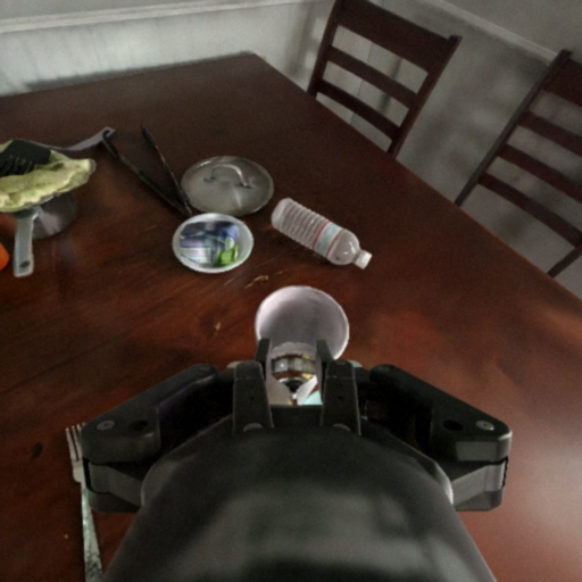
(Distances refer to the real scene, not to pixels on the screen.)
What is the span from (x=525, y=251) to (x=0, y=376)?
1.526 m

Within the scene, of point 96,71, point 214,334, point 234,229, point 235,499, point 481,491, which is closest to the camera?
point 235,499

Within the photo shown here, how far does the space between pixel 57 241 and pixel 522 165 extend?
4.090 feet

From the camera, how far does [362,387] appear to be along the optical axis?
0.146 metres

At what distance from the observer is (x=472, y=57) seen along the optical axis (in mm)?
1134

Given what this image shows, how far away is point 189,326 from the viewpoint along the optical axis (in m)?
0.532

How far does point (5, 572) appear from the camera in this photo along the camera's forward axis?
0.351 metres

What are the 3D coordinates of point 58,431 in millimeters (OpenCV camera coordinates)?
(-293, 177, 429)

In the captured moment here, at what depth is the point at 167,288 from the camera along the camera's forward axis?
0.566 meters

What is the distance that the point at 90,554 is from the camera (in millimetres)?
362

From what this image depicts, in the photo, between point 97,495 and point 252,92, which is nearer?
point 97,495

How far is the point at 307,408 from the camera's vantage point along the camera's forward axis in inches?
4.78

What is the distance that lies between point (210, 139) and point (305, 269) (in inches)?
17.11

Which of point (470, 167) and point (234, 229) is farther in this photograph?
point (470, 167)

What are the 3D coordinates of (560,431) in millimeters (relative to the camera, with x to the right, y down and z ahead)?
(403, 210, 508)

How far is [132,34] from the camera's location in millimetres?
895

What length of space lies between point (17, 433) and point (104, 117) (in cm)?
71.5
